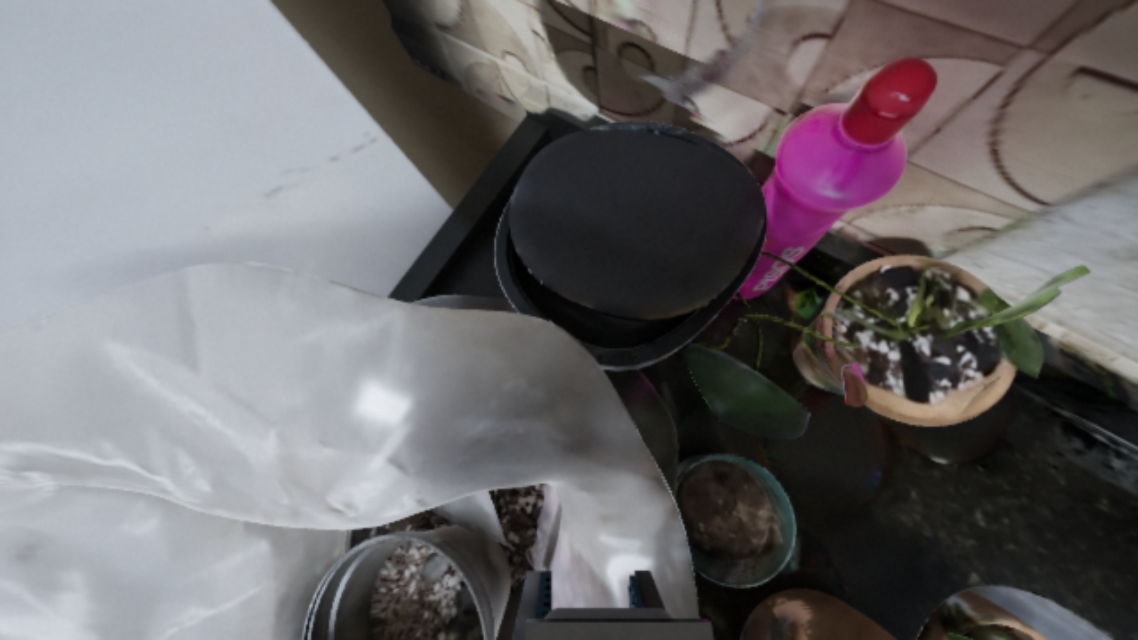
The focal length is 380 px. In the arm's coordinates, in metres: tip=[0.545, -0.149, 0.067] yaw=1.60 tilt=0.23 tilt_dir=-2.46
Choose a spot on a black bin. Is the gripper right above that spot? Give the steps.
Black bin: pixel (580, 248)
Where the gripper would land: (601, 536)
Gap right in the image ≈ -0.011 m
Gap up in the image ≈ 0.176 m
Image right, in the arm's axes = (cos(yaw), sin(yaw)) = (cos(1.60), sin(1.60)) = (-0.029, 1.000)
Image up, in the arm's axes = (-sin(yaw), cos(yaw)) = (-1.000, -0.029)
Move = gap right * image right + gap up * image up = -0.011 * (-0.029, 1.000) + 0.176 * (-1.000, -0.029) = (-0.176, -0.016) m
New position = tip + move = (0.545, -0.149) + (-0.176, -0.016) = (0.369, -0.165) m
Length of the move = sqrt((-0.176)^2 + (-0.016)^2) = 0.177 m
Lined up (within 0.02 m)? 0.177 >= 0.02, so no
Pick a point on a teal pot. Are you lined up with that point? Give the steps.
Teal pot: pixel (770, 552)
Where the gripper would land: (601, 536)
Gap right in the image ≈ 0.125 m
Gap up in the image ≈ -0.041 m
Image right, in the arm's axes = (cos(yaw), sin(yaw)) = (cos(1.60), sin(1.60)) = (-0.029, 1.000)
Image up, in the arm's axes = (-sin(yaw), cos(yaw)) = (-1.000, -0.029)
Move = gap right * image right + gap up * image up = 0.125 * (-0.029, 1.000) + (-0.041) * (-1.000, -0.029) = (0.037, 0.126) m
New position = tip + move = (0.545, -0.149) + (0.037, 0.126) = (0.582, -0.023) m
Length of the move = sqrt(0.037^2 + 0.126^2) = 0.131 m
Lined up (within 0.02 m)? 0.131 >= 0.02, so no
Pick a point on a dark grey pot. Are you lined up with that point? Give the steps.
Dark grey pot: pixel (336, 608)
Where the gripper would land: (601, 536)
Gap right in the image ≈ -0.157 m
Gap up in the image ≈ -0.046 m
Image right, in the arm's axes = (cos(yaw), sin(yaw)) = (cos(1.60), sin(1.60)) = (-0.029, 1.000)
Image up, in the arm's axes = (-sin(yaw), cos(yaw)) = (-1.000, -0.029)
Move = gap right * image right + gap up * image up = -0.157 * (-0.029, 1.000) + (-0.046) * (-1.000, -0.029) = (0.051, -0.156) m
New position = tip + move = (0.545, -0.149) + (0.051, -0.156) = (0.596, -0.305) m
Length of the move = sqrt(0.051^2 + (-0.156)^2) = 0.164 m
Lined up (within 0.02 m)? 0.164 >= 0.02, so no
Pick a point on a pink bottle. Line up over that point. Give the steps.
Pink bottle: pixel (804, 159)
Where the gripper would land: (601, 536)
Gap right in the image ≈ 0.122 m
Gap up in the image ≈ 0.209 m
Image right, in the arm's axes = (cos(yaw), sin(yaw)) = (cos(1.60), sin(1.60)) = (-0.029, 1.000)
Image up, in the arm's axes = (-sin(yaw), cos(yaw)) = (-1.000, -0.029)
Move = gap right * image right + gap up * image up = 0.122 * (-0.029, 1.000) + 0.209 * (-1.000, -0.029) = (-0.213, 0.116) m
New position = tip + move = (0.545, -0.149) + (-0.213, 0.116) = (0.332, -0.033) m
Length of the move = sqrt((-0.213)^2 + 0.116^2) = 0.243 m
Lined up to begin with (within 0.02 m)? 0.243 >= 0.02, so no
